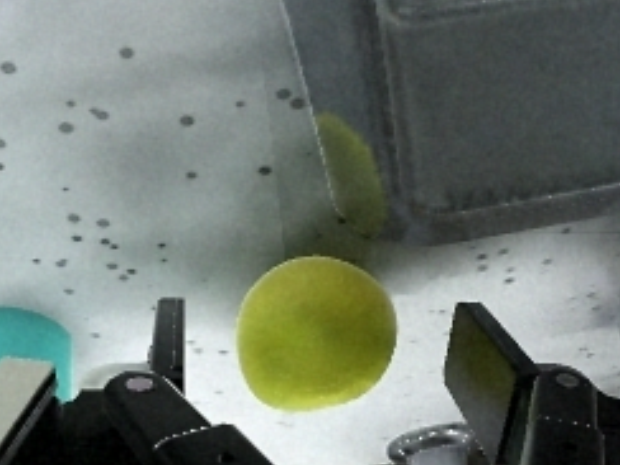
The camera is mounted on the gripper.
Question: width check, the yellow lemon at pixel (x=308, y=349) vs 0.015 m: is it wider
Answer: yes

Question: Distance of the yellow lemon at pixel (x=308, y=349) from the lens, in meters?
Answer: 0.157 m

